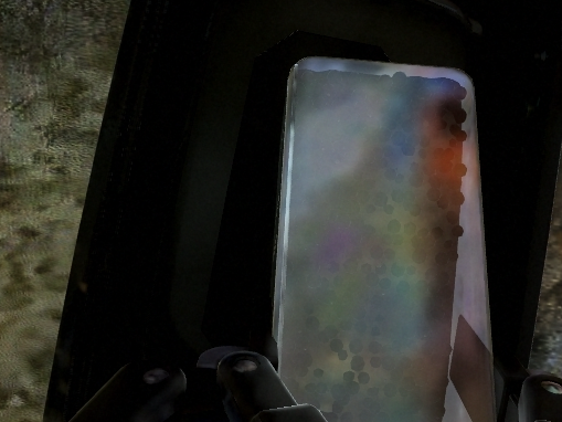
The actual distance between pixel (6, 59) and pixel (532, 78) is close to 7.9 in.
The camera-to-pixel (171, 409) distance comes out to 4.4 in.
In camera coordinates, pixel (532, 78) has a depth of 7.8 in.
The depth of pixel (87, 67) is 9.0 in.
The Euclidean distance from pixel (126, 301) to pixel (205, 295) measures 1.2 in.
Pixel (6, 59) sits 9.0 in from the camera.
